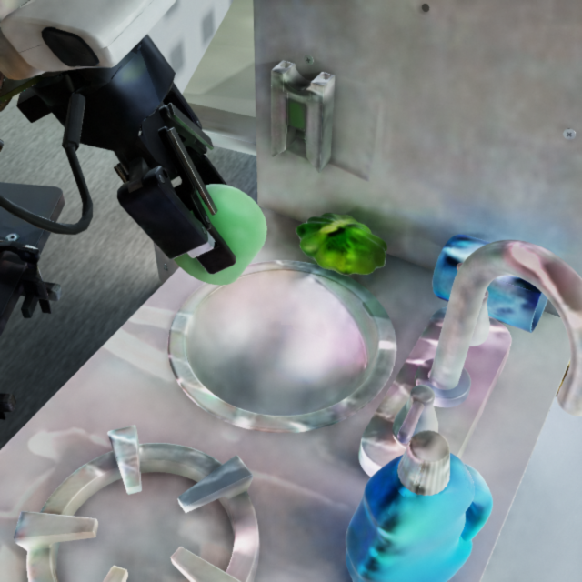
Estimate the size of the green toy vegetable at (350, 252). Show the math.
Actual size ~ 6.9 cm
Opposite edges: (308, 219), (373, 270)
Apparent size = sqrt((373 - 308)**2 + (270 - 219)**2) = 83 px
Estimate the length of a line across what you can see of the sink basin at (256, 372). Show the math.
Actual size ~ 16.7 cm
Opposite edges: (167, 346), (396, 346)
Apparent size = 396 - 167 = 229 px
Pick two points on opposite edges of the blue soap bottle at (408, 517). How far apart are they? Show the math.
Actual size ~ 7.3 cm
Opposite edges: (352, 517), (489, 517)
Apparent size = 489 - 352 = 137 px
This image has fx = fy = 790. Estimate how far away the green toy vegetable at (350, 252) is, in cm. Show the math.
Distance from the camera = focal length * actual size / apparent size = 790 * 6.9 / 83 = 65.7 cm
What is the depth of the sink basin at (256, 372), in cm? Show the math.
Distance from the camera = focal length * actual size / apparent size = 790 * 16.7 / 229 = 57.6 cm
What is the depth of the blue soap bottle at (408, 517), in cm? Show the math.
Distance from the camera = focal length * actual size / apparent size = 790 * 7.3 / 137 = 42.1 cm
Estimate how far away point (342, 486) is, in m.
0.494
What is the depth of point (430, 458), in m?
0.360
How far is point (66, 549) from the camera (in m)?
0.461
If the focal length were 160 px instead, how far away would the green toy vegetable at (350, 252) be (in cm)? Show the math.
Distance from the camera = focal length * actual size / apparent size = 160 * 6.9 / 83 = 13.3 cm
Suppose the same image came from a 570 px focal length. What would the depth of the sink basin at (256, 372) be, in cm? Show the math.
Distance from the camera = focal length * actual size / apparent size = 570 * 16.7 / 229 = 41.6 cm
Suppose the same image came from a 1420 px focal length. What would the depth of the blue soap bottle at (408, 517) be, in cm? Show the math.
Distance from the camera = focal length * actual size / apparent size = 1420 * 7.3 / 137 = 75.7 cm
